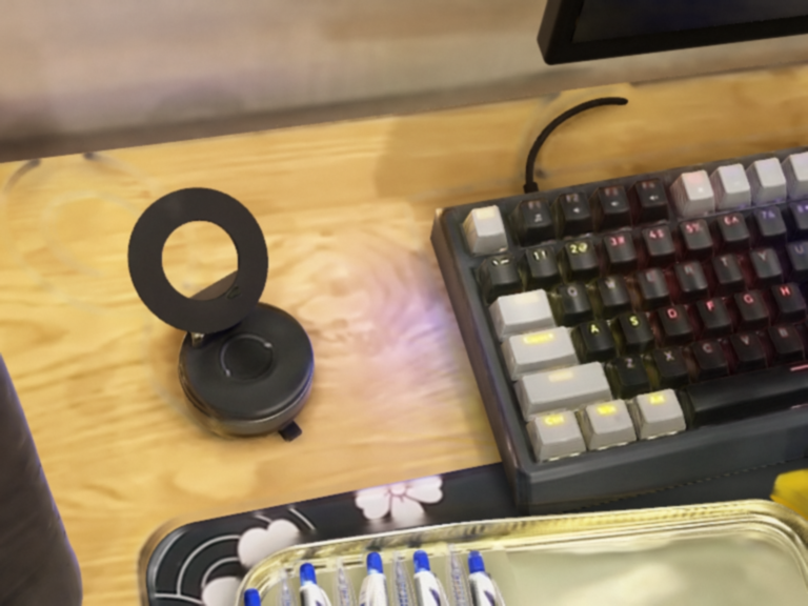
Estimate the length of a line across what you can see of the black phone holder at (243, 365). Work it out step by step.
True size ≈ 11.5 cm
Edge pixels: (169, 193), (274, 433)
Apparent size = sqrt((274 - 169)^2 + (433 - 193)^2) = 262 px
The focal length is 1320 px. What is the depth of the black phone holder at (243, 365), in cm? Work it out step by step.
Distance = focal length * true size / apparent size = 1320 * 11.5 / 262 = 57.9 cm
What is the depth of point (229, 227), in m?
0.560
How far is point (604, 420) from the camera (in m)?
0.576
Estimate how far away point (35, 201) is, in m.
0.639
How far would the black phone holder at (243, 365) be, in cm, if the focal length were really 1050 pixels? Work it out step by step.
Distance = focal length * true size / apparent size = 1050 * 11.5 / 262 = 46.1 cm
